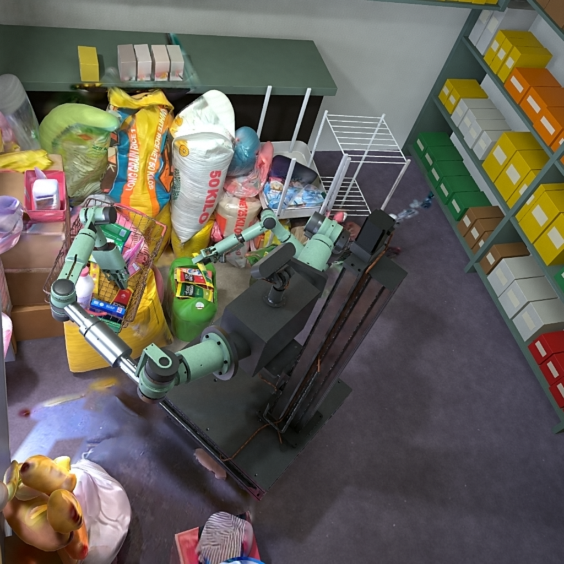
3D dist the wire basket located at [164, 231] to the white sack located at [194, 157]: 1.2 ft
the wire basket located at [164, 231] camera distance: 7.1 ft
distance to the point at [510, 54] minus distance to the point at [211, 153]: 1.7 ft
